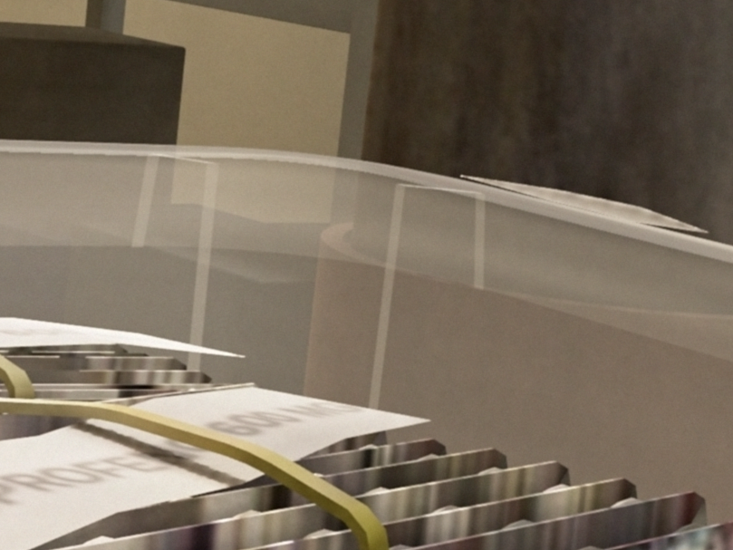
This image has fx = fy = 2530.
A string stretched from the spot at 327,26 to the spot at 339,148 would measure 9 centimeters.
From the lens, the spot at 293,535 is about 23 centimeters away.
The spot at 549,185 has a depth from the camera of 73 centimeters.
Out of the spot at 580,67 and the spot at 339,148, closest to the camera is the spot at 580,67.
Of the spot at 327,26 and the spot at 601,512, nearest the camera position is the spot at 601,512.
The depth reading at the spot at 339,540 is 23 centimeters.
